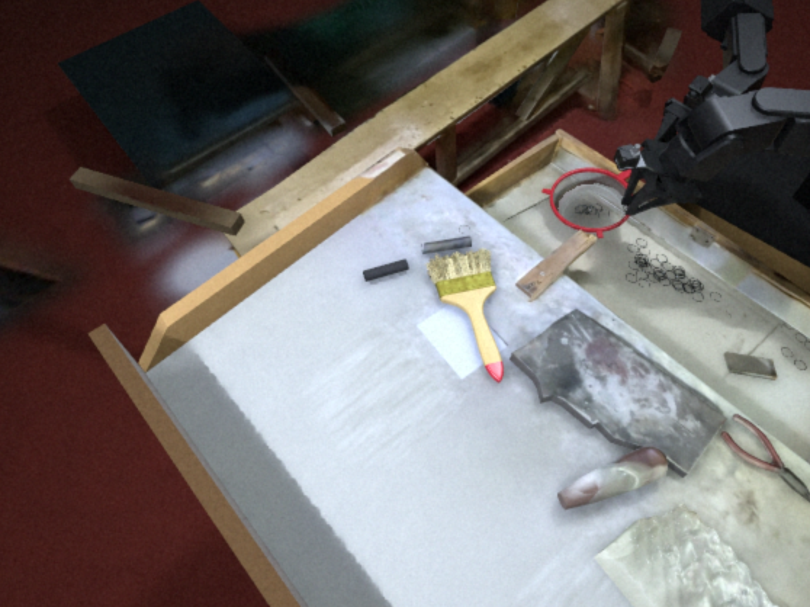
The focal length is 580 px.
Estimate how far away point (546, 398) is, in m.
0.684
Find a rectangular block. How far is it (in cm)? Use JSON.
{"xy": [741, 366], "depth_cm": 84.5}
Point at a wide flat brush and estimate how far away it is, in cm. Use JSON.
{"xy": [473, 285], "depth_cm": 77.0}
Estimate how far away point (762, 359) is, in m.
0.858
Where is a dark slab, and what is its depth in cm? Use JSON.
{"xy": [597, 384], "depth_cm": 68.9}
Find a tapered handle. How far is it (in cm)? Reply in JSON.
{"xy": [640, 469], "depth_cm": 61.5}
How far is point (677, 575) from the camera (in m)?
0.577
